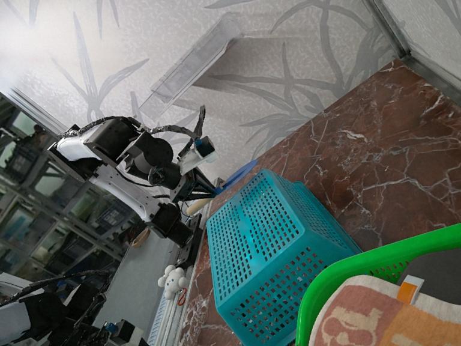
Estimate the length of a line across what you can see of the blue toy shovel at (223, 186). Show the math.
True size ≈ 20.9 cm
Opposite edges: (187, 214), (258, 161)
Size in the image = sqrt((258 - 187)^2 + (214 - 161)^2) = 89 px
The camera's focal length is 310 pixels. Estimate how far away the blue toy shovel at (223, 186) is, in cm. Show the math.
Depth = focal length * true size / size in the image = 310 * 20.9 / 89 = 72.8 cm
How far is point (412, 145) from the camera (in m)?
0.567
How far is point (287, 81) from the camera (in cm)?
96.1
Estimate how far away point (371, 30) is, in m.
0.852
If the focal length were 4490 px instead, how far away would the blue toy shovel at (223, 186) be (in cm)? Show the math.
Depth = focal length * true size / size in the image = 4490 * 20.9 / 89 = 1054.4 cm
